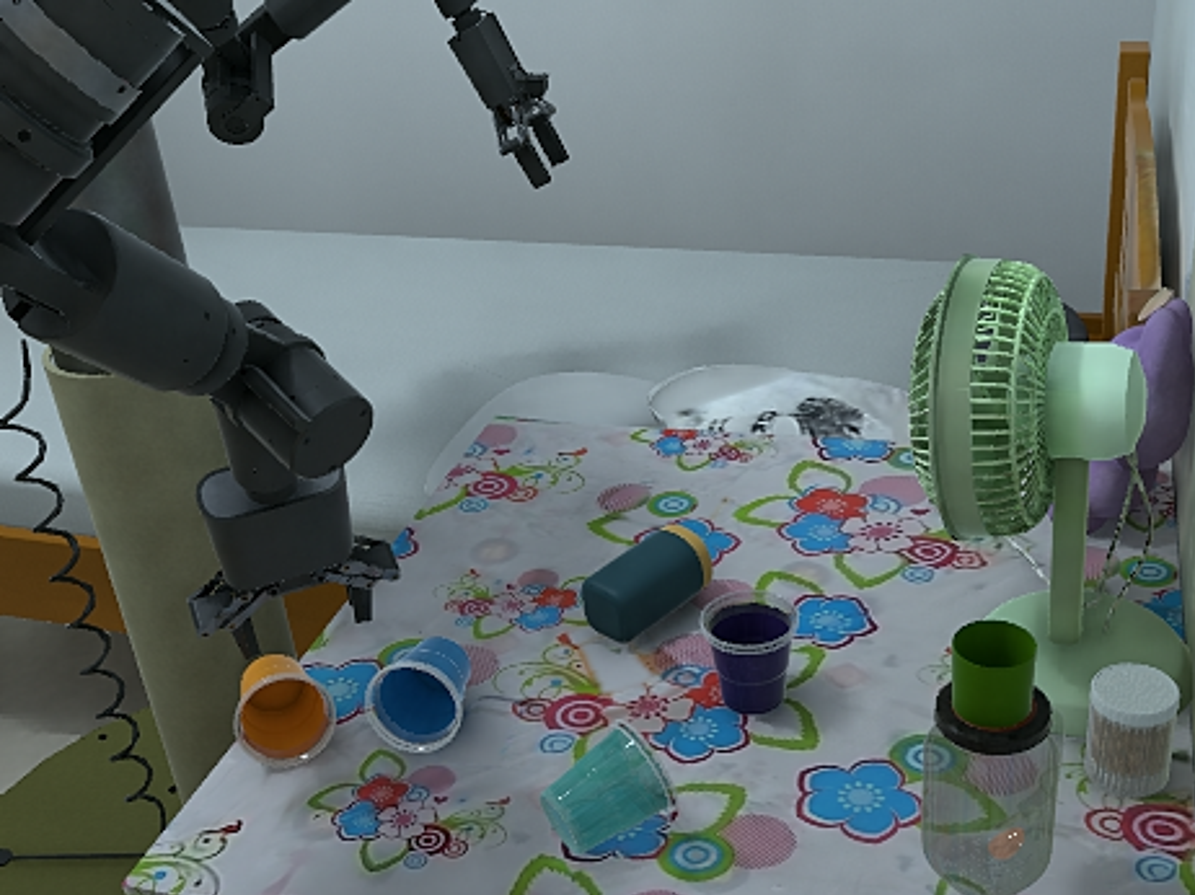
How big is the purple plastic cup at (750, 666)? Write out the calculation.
Actual size ~ 10.1 cm
Endpoints: (750, 589), (750, 716)
Apparent size = 716 - 589 = 127 px
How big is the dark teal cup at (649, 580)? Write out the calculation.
Actual size ~ 12.2 cm
Endpoints: (589, 623), (703, 543)
Apparent size = sqrt((703 - 589)**2 + (623 - 543)**2) = 139 px
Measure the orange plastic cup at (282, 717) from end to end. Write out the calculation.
Actual size ~ 8.9 cm
Endpoints: (240, 680), (320, 752)
Apparent size = sqrt((320 - 240)**2 + (752 - 680)**2) = 108 px
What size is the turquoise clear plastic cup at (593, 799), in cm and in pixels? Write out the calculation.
Actual size ~ 9.6 cm
Endpoints: (553, 826), (659, 756)
Apparent size = sqrt((659 - 553)**2 + (826 - 756)**2) = 127 px
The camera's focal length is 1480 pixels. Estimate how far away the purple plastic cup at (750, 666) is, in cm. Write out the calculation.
Distance = focal length * actual size / apparent size = 1480 * 10.1 / 127 = 117.7 cm
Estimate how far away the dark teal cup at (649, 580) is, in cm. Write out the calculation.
Distance = focal length * actual size / apparent size = 1480 * 12.2 / 139 = 129.9 cm
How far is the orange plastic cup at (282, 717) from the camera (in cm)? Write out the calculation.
Distance = focal length * actual size / apparent size = 1480 * 8.9 / 108 = 122.0 cm
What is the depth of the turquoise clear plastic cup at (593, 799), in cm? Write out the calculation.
Distance = focal length * actual size / apparent size = 1480 * 9.6 / 127 = 111.9 cm
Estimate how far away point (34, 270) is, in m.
0.646
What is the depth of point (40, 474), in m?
2.091
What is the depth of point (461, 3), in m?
1.762
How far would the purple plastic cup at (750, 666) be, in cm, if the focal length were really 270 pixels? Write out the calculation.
Distance = focal length * actual size / apparent size = 270 * 10.1 / 127 = 21.5 cm
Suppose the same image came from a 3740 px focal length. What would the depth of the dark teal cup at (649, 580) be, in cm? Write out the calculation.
Distance = focal length * actual size / apparent size = 3740 * 12.2 / 139 = 328.3 cm
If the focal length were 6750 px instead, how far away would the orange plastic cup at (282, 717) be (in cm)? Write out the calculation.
Distance = focal length * actual size / apparent size = 6750 * 8.9 / 108 = 556.2 cm
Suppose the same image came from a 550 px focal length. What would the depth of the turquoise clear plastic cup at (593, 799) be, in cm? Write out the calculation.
Distance = focal length * actual size / apparent size = 550 * 9.6 / 127 = 41.6 cm
